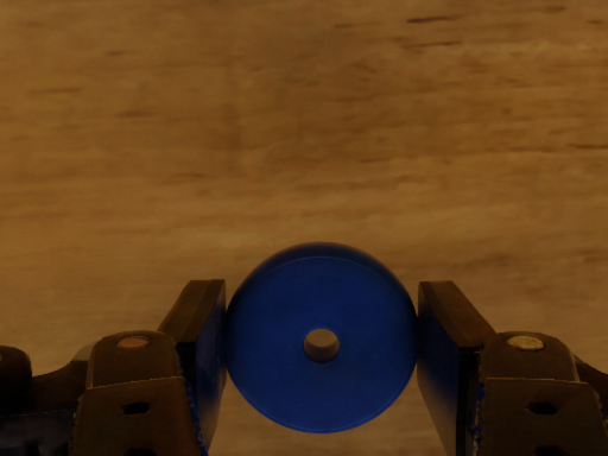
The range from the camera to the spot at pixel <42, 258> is 19.1 centimeters.
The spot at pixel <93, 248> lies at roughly 19.1 centimeters from the camera.
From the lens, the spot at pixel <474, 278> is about 19.2 centimeters away.
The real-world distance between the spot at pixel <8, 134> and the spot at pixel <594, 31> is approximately 15.3 centimeters.
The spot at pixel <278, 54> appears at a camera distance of 18.1 centimeters.
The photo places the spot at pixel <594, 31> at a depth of 18.0 centimeters.
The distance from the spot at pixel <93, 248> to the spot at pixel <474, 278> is 10.3 centimeters.
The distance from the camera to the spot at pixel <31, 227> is 19.0 centimeters.
